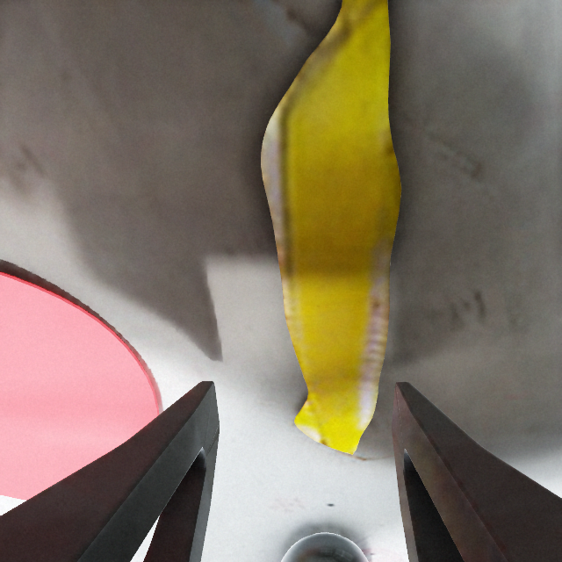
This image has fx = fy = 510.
Tell me how far the end effector's fingertips are from the spot at pixel x=3, y=350. Answer: 74mm
The spot at pixel x=34, y=294: how far in front of the fingers, along the direction the hand points? Answer: 6mm
In this wrist-cam shot, is the spot at pixel x=12, y=290 right of the fingers? Reply YES or NO. Answer: NO
If we only count the gripper's forward direction, how far is the spot at pixel x=12, y=290 from the fingertips? Answer: 6mm
Tell me the horizontal and vertical moves to align the end effector with the spot at pixel x=34, y=294. Answer: 60mm left; 22mm up
Along the gripper's own up/down axis, how far is the spot at pixel x=12, y=290 from the gripper's pointing line? Answer: 24mm up
